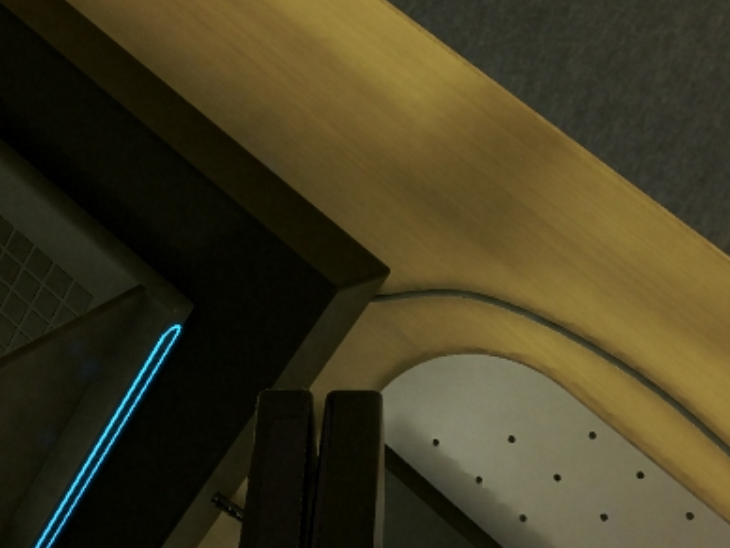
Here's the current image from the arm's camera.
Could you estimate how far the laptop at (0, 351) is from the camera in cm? 68.9
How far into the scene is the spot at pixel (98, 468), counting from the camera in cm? 70.0
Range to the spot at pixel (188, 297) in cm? 65.2
